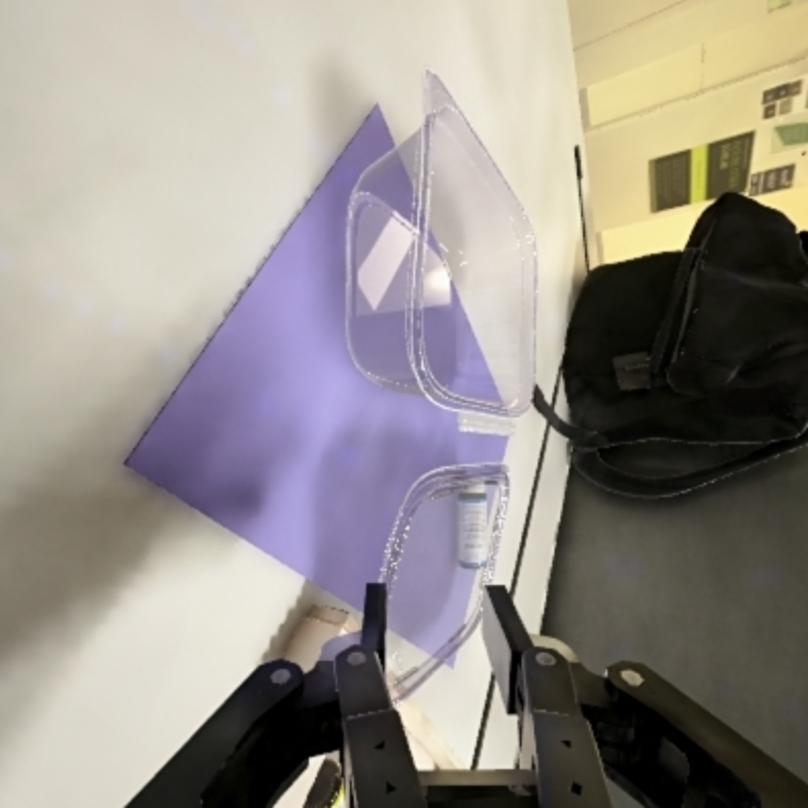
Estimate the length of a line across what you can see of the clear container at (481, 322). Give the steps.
Physical size ≈ 15.1 cm
Edge pixels: (441, 80), (441, 407)
Size in the image = 407 - 80 = 327 px
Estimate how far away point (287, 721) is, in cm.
10.8
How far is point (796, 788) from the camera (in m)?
0.084
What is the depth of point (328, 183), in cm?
23.5
